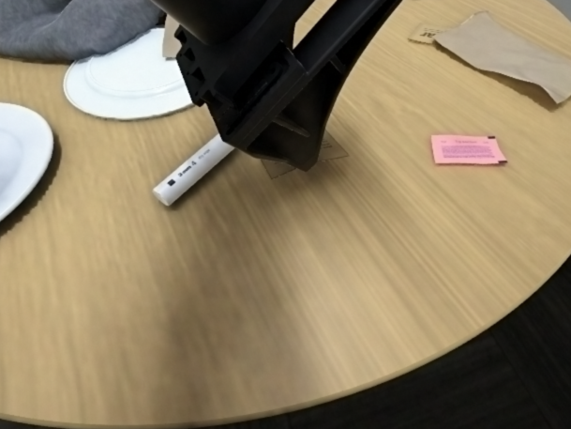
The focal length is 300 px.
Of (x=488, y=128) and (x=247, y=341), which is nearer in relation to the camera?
(x=247, y=341)

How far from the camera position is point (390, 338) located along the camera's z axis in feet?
0.597

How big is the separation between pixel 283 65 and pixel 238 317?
14.9cm

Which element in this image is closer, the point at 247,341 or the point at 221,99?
the point at 221,99

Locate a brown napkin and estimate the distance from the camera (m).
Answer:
[550,68], 0.311 m

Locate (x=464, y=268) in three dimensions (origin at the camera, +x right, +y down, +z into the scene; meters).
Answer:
(0.125, 0.037, 0.202)

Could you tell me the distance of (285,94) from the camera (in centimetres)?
13.2

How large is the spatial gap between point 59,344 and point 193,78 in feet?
0.586

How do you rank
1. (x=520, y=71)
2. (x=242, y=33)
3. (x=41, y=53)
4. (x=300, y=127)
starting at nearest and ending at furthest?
1. (x=242, y=33)
2. (x=300, y=127)
3. (x=520, y=71)
4. (x=41, y=53)

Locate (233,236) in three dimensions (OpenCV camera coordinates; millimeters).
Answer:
(-38, 16, 227)

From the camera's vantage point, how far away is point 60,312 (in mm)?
205

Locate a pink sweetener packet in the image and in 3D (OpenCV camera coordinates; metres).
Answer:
(449,151), at (0.147, -0.056, 0.256)

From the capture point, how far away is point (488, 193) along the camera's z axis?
23.4 centimetres

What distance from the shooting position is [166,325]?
196mm

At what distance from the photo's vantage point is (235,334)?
190 mm

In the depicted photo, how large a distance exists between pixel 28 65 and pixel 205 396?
42.9cm

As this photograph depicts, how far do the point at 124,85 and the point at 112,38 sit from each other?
80mm

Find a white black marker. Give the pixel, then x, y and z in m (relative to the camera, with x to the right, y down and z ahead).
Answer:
[188, 178], at (-0.076, -0.029, 0.243)

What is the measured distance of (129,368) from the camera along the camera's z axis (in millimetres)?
184

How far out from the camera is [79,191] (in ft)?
0.851
